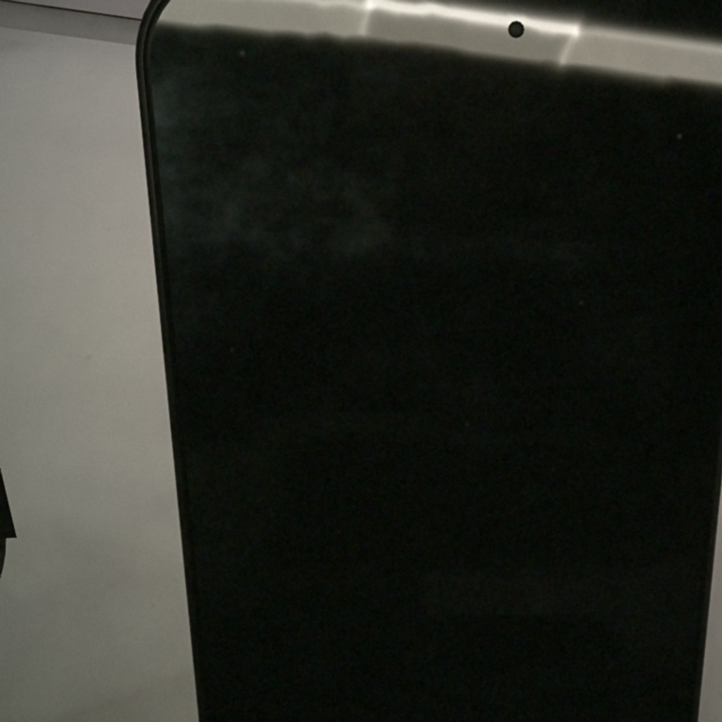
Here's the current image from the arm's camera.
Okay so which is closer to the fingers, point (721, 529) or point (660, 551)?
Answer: point (660, 551)
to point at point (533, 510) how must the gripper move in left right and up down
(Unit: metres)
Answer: right 0.009 m, down 0.023 m
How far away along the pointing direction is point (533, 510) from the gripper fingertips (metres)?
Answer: 0.026 m
